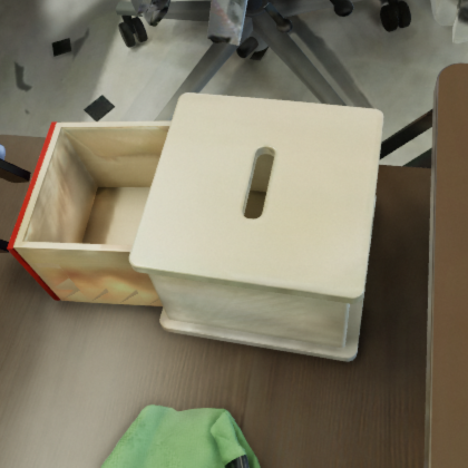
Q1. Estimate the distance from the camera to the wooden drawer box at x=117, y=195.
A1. 23.6 inches

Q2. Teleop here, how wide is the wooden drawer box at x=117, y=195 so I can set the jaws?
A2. 9.8 inches

